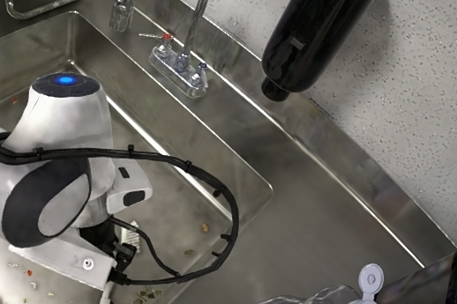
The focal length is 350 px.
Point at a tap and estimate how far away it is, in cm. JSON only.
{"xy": [170, 70], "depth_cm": 68.0}
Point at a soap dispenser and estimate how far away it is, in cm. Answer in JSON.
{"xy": [322, 33], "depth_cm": 43.8}
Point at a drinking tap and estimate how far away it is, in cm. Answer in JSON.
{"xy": [125, 8], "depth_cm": 68.5}
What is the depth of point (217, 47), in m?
0.706
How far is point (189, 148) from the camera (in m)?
0.727
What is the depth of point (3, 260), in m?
0.556
